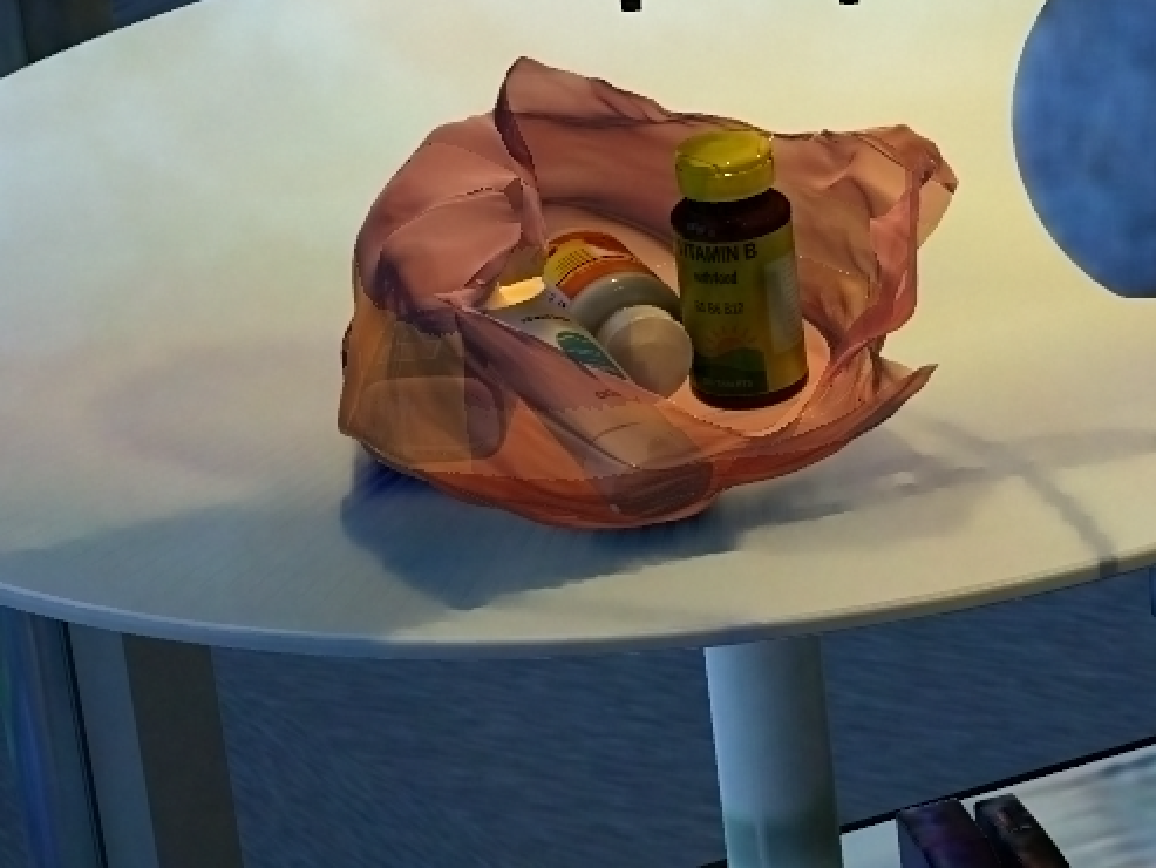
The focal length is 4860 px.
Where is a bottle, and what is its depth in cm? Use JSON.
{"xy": [751, 364], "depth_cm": 198.4}
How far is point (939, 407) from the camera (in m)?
1.991
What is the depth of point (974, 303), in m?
2.089
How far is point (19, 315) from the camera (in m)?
2.180
